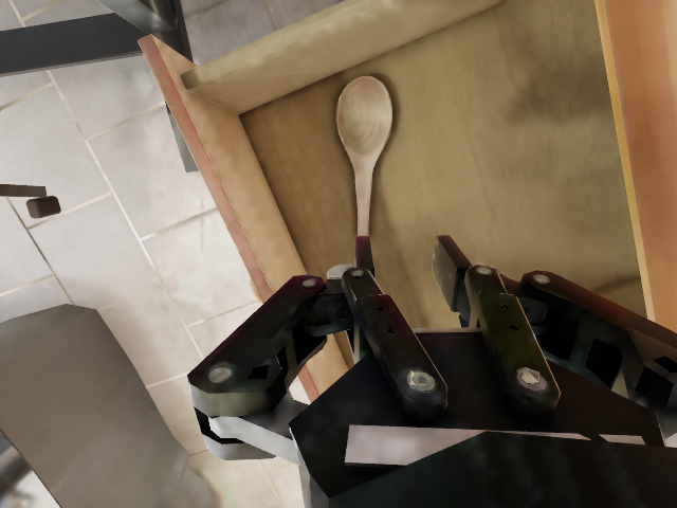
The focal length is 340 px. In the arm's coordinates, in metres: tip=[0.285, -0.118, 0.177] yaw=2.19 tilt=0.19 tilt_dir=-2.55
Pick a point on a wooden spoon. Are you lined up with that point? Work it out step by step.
Wooden spoon: pixel (364, 147)
Where the gripper would land: (369, 205)
Error right in the image ≈ -0.005 m
Error up in the image ≈ 0.058 m
Image right, in the arm's axes = (cos(yaw), sin(yaw)) = (cos(2.19), sin(2.19)) = (-0.580, 0.814)
Image up, in the arm's axes = (-sin(yaw), cos(yaw)) = (-0.814, -0.580)
Move = error right × image right + error up × image up = -0.005 × (-0.580, 0.814) + 0.058 × (-0.814, -0.580) = (-0.044, -0.038) m
Goal = tip + move = (0.285, -0.118) + (-0.044, -0.038) = (0.241, -0.156) m
Length of the move = √((-0.044)² + (-0.038)²) = 0.058 m
Lined up (within 0.02 m)? 0.058 ≥ 0.02, so no
